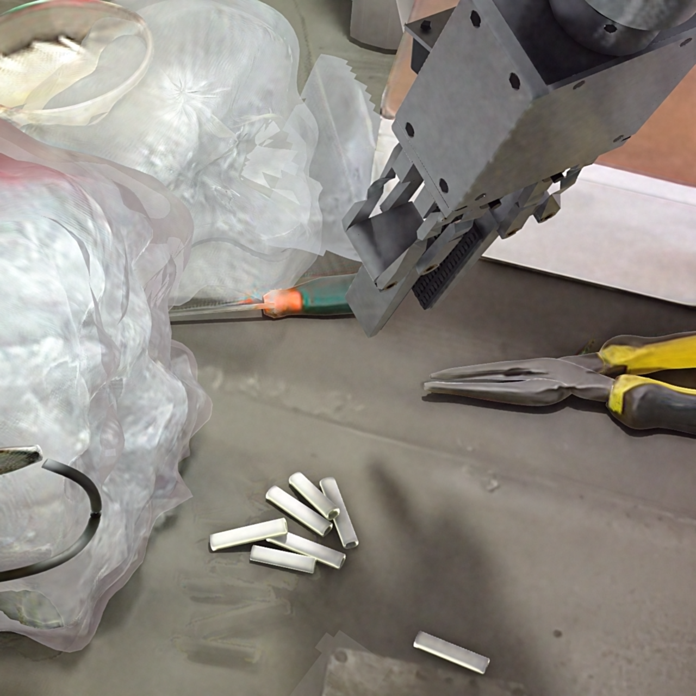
- How far does the camera sit from the surface at column 355, row 542?
- 0.710 m
- Looking at this photo, what's the depth of the green orange screwdriver at column 315, row 293?
- 0.802 m
- How much distance lies between the green orange screwdriver at column 315, row 293 and the loose white sleeve at column 229, row 541, point to point?
- 0.160 m
- What is the distance between the camera and the loose white sleeve at column 229, row 541?
- 0.701 m
